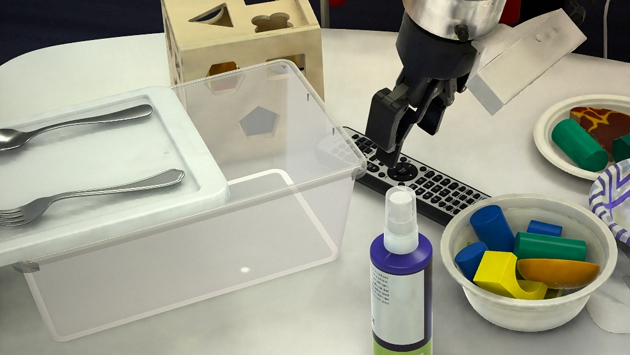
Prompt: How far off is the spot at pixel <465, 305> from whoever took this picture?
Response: About 1.4 m from the camera.

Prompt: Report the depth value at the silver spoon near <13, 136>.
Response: Maybe 1.4 m.

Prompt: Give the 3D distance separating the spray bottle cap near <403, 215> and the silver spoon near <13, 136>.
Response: It comes to 0.4 m.

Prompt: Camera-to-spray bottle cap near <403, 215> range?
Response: Estimated at 1.2 m.

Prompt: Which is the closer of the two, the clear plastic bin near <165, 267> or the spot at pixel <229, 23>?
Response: The clear plastic bin near <165, 267> is nearer.

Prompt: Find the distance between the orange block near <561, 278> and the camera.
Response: I'd say 1.3 m.

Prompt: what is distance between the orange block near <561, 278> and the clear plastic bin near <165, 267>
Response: Approximately 0.3 m.

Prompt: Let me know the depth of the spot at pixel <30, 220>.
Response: 1.3 m, roughly.

